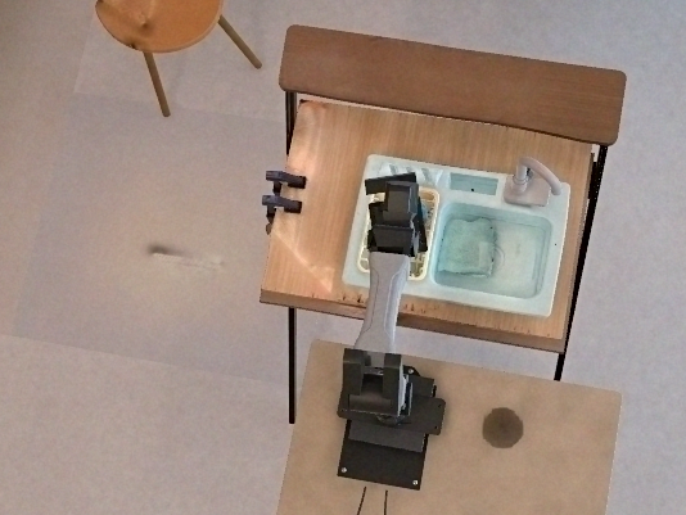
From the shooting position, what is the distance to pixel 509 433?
2267mm

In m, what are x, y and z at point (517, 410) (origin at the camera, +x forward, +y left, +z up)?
(2.277, -0.328, -0.288)

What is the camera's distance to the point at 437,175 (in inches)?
89.75

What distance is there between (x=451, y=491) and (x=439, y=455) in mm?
70

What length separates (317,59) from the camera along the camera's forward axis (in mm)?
2371

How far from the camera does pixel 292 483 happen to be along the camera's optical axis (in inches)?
90.01

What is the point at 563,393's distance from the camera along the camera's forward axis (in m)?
2.275

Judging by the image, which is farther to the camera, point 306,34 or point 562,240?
point 306,34

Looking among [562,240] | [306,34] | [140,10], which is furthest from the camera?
[140,10]

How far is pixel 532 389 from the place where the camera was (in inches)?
89.89

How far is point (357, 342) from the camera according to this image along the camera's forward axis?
1876 millimetres

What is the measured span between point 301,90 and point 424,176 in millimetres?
298

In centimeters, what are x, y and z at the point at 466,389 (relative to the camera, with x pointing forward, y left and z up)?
(229.6, -23.6, -25.2)

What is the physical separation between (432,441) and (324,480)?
0.218m

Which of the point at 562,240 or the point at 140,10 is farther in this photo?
the point at 140,10

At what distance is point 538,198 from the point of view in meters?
2.255

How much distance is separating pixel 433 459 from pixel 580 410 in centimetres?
28.9
